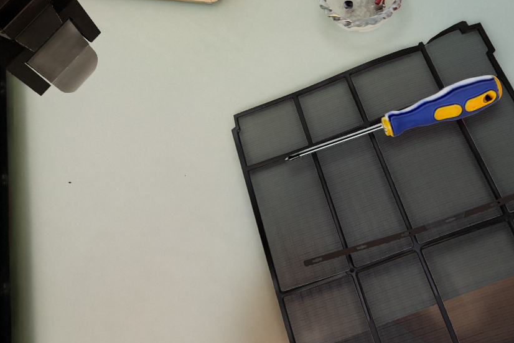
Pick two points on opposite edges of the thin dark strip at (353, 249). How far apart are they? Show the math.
Actual size ≈ 10.8 cm
Edge pixels: (304, 264), (426, 228)
Size in the image = √((426 − 304)² + (264 − 228)²) = 127 px
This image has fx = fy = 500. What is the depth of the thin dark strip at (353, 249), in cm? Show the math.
Distance = focal length × actual size ÷ size in the image = 500 × 10.8 ÷ 127 = 42.5 cm
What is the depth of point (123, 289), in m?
0.483
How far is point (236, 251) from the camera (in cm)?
47.2
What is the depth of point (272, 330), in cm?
43.9
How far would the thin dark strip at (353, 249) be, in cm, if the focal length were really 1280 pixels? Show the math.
Distance = focal length × actual size ÷ size in the image = 1280 × 10.8 ÷ 127 = 108.9 cm
